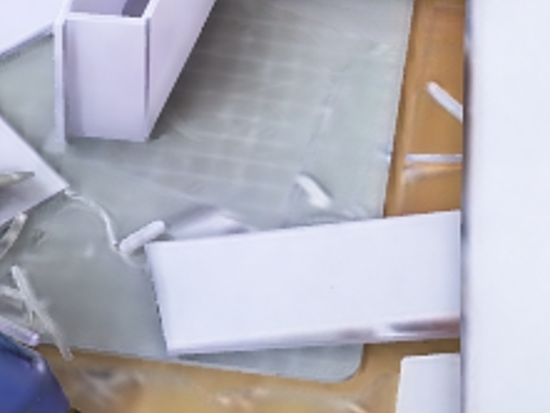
**Question:** Give the depth of the grey cutting mat at 257,123 relative to the camera. (in centimeters)
**Answer:** 68.3 centimetres

**Question:** What's the camera's distance to the spot at pixel 140,357 in centimeters?
**Answer:** 61.6 centimetres

**Question:** How far does the camera sit from the spot at pixel 133,105 in centimeters?
**Answer:** 65.8 centimetres

**Question:** Compute the depth of the spot at pixel 543,63 in camera coordinates. (in centimeters)
**Answer:** 68.9 centimetres

**Question:** What is the distance between the camera and the spot at pixel 521,95 in centimeters?
**Answer:** 68.1 centimetres

